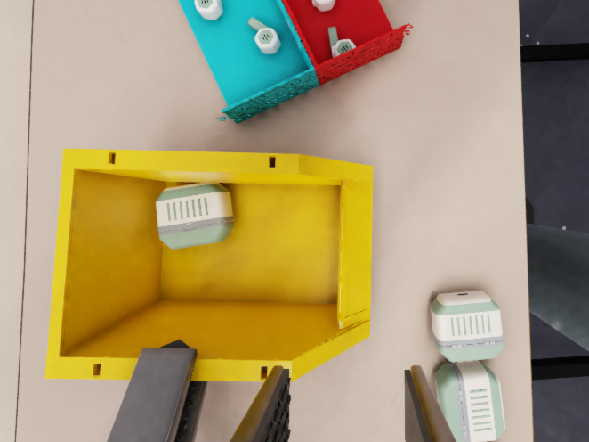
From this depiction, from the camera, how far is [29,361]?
0.29 m

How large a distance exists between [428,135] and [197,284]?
0.21 metres

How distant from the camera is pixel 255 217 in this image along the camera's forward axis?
234mm

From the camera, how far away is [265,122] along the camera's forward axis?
0.752 ft

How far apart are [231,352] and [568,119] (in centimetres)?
125.8

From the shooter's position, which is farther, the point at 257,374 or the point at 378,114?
the point at 378,114

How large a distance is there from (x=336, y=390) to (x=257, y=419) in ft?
0.55

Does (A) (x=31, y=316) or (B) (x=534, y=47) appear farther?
(B) (x=534, y=47)

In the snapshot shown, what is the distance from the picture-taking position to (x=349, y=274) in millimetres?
188

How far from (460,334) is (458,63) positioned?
0.20m

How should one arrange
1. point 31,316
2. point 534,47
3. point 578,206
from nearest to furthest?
point 31,316, point 534,47, point 578,206

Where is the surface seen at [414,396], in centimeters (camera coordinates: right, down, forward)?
(3.9, 5.4, 9.3)

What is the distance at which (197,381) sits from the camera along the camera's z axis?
7.05 inches

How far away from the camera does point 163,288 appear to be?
25.3 centimetres

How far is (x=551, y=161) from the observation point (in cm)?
83.0

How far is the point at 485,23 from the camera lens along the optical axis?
183 mm

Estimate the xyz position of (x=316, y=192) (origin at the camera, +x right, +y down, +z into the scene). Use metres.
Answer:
(0.020, -0.024, 0.222)
